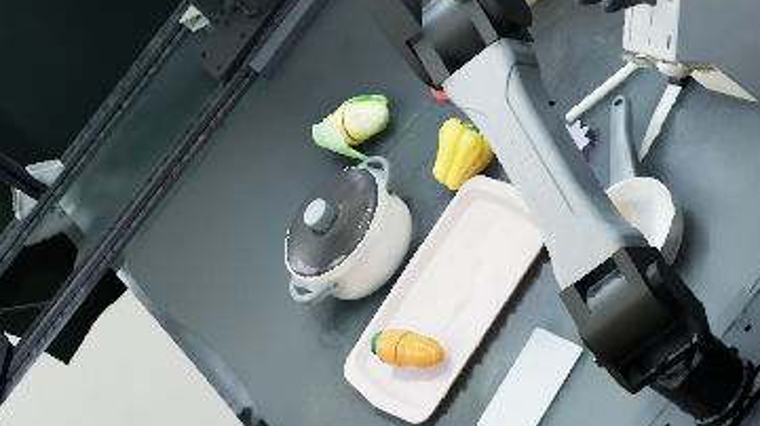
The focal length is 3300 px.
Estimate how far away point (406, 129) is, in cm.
308.3
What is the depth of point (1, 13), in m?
3.351
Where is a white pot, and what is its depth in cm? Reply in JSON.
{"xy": [389, 226], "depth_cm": 295.8}
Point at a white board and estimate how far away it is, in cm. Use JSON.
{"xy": [552, 372], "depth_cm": 275.8}
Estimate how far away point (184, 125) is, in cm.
335.0
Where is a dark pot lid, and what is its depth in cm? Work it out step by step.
Location: (343, 207)
Edges: (297, 273), (367, 169)
Size in pixels = √((367 - 297)² + (273 - 169)²) = 125 px
Actual size ≈ 11.3 cm
Depth = focal length × actual size / size in pixels = 3300 × 11.3 / 125 = 298.3 cm
